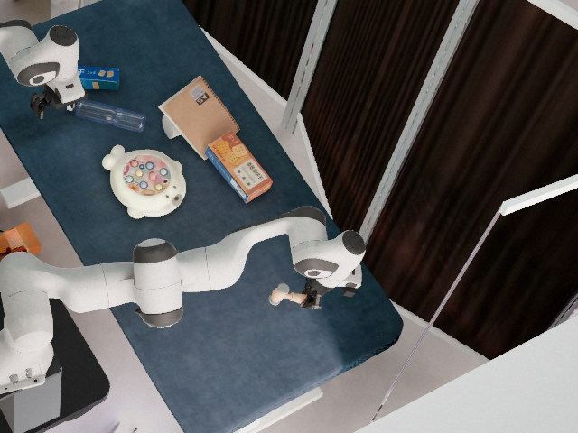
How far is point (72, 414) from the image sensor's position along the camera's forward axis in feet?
13.370

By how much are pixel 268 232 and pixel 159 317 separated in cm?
36.2

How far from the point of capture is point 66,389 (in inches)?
161.54

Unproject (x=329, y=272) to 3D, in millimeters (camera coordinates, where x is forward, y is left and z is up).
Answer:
(3324, -101, -141)

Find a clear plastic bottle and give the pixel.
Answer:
(120, 114)

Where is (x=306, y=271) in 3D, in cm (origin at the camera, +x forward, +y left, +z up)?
(330.6, -4.4, -13.6)

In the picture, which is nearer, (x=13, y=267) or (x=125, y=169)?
(x=13, y=267)

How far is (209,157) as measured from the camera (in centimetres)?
391.4

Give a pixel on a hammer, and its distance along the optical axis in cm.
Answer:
[277, 297], 354.6 cm

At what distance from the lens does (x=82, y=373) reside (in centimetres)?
413.7

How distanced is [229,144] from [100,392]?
889 millimetres

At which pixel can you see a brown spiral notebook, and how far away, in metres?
(211, 120), 3.950 metres

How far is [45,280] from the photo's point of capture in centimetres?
323.0

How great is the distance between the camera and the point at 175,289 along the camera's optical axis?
10.555 ft

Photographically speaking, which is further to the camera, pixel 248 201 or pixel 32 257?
pixel 248 201

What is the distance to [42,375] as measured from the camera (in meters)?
3.501

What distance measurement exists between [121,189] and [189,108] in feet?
1.087

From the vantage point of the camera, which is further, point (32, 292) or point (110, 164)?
point (110, 164)

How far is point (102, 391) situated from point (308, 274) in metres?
1.089

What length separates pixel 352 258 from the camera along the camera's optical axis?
330.4cm
